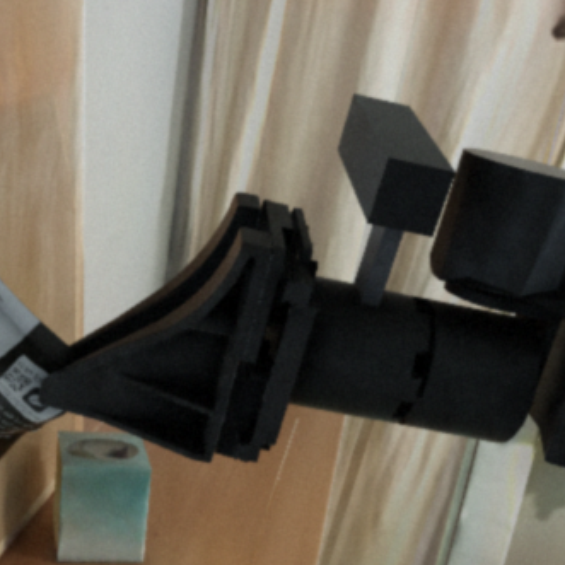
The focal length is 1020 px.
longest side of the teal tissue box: 0.17 m
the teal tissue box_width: 0.12 m
